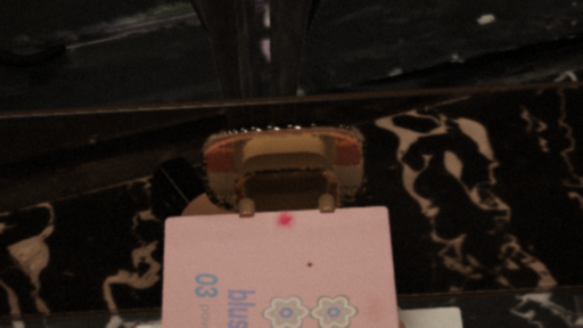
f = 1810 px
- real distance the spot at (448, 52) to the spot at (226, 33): 0.308 m
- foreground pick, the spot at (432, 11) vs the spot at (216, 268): The spot at (216, 268)
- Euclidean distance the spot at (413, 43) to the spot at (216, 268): 0.369 m
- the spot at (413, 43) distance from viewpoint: 0.760 m
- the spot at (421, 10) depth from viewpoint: 0.776 m
